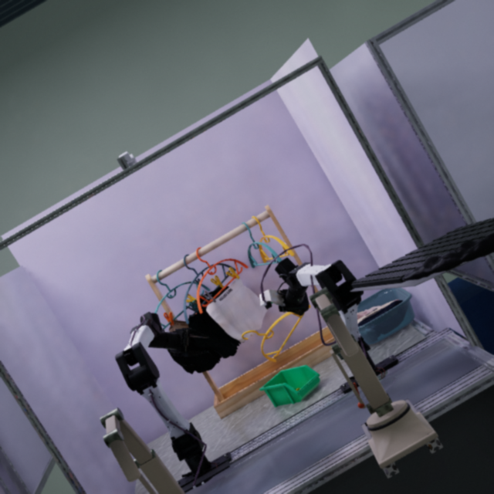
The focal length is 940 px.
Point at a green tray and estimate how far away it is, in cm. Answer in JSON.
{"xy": [276, 394], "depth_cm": 319.7}
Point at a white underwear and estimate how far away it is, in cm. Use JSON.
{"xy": [241, 315], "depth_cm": 353.9}
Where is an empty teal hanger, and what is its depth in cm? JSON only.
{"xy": [272, 251], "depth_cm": 337.2}
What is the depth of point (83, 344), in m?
3.704
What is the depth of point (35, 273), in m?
3.683
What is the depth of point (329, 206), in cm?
371.9
